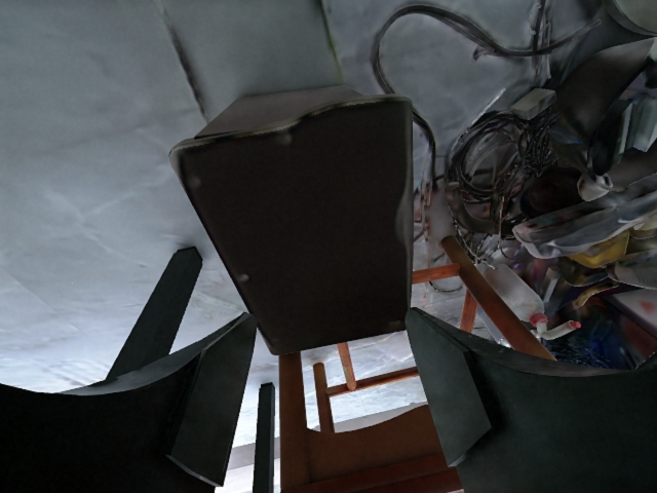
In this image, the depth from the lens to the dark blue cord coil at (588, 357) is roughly 608 mm.
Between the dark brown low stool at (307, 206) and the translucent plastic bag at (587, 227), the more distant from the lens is the translucent plastic bag.
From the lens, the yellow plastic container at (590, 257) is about 564 mm away.
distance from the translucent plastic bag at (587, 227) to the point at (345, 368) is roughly 594 mm
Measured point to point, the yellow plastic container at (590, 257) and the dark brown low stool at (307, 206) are 641 mm apart.
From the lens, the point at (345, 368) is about 707 mm away.
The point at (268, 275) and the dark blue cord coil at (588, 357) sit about 747 mm from each other.
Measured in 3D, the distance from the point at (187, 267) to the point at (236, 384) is 458 mm.
